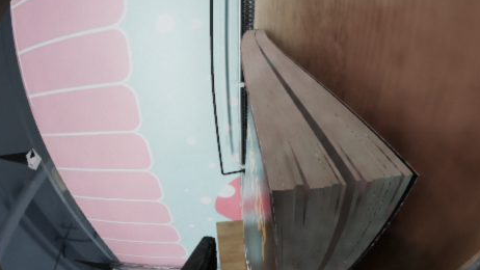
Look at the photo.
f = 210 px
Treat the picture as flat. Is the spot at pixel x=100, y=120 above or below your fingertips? above
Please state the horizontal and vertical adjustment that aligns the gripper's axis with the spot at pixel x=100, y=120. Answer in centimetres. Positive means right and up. [-31.9, -5.1]
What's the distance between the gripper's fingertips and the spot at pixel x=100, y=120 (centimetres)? 42.8
